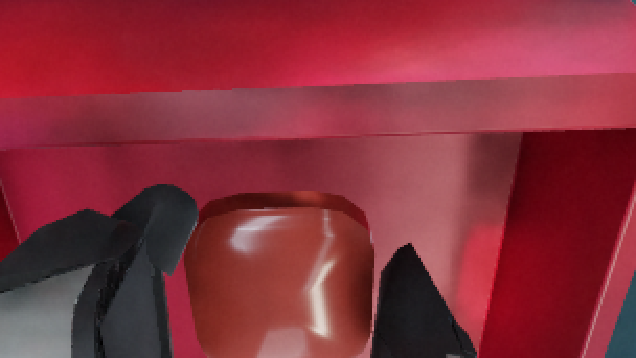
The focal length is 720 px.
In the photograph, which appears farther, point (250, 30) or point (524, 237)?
point (524, 237)

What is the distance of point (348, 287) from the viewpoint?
4.89 inches

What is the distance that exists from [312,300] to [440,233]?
0.052 meters

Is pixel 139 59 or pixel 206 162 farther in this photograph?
pixel 206 162

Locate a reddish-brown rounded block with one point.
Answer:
(285,277)

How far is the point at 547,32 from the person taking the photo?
0.104m

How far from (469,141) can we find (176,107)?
0.078 meters

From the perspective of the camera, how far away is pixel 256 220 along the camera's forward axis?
4.60 inches

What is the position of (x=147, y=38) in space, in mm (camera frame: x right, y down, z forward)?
(-25, -21, 106)

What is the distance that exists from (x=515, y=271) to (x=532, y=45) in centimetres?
7.2

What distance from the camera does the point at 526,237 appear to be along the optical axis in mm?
153

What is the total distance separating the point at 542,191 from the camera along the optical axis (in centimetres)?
14.2

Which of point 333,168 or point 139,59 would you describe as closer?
point 139,59

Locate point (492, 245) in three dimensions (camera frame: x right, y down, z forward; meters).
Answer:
(0.041, 0.016, 0.171)

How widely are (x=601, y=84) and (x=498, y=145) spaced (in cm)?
6.0

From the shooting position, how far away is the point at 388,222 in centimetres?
16.6

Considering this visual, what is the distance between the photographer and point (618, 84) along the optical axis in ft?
0.311

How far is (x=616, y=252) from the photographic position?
0.366ft
